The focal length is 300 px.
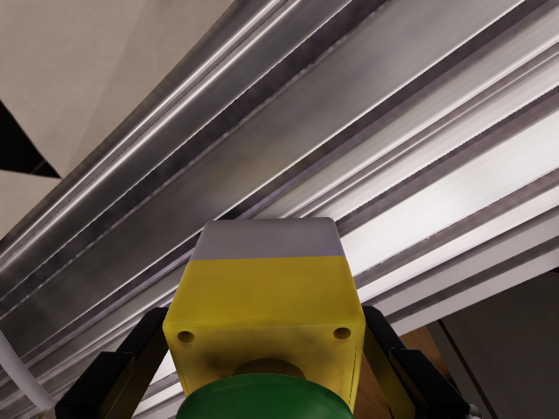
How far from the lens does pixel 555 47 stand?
122mm

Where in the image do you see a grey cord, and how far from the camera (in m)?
(19, 372), 0.186 m

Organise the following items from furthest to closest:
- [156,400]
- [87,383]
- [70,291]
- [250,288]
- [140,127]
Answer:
1. [156,400]
2. [70,291]
3. [140,127]
4. [250,288]
5. [87,383]

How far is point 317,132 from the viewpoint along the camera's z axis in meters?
0.137

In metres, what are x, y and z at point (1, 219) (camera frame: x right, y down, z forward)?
(-0.147, 0.005, 0.157)

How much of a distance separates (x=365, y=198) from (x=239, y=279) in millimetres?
77

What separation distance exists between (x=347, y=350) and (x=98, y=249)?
145 mm

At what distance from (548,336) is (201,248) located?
1.856 ft

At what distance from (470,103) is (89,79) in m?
0.165

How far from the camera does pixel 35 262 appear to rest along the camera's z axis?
6.87 inches

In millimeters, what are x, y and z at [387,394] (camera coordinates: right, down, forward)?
(36, 63, 100)

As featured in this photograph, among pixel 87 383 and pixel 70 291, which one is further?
pixel 70 291

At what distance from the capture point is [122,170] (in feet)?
0.481

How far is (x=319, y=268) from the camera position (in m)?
0.121

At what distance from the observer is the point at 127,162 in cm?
14.4

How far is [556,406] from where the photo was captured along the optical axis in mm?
428

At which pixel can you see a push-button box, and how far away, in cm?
(266, 285), 11.4 cm

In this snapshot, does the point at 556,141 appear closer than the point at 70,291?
Yes

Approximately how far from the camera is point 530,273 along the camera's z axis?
17.5 centimetres
